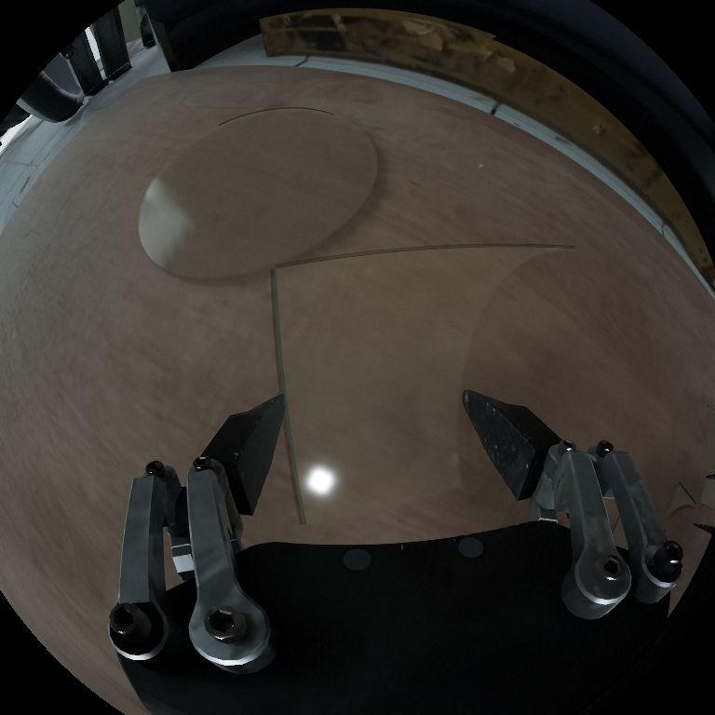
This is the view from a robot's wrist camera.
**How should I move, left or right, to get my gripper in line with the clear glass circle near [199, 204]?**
Left

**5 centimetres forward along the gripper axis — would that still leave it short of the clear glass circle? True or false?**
True

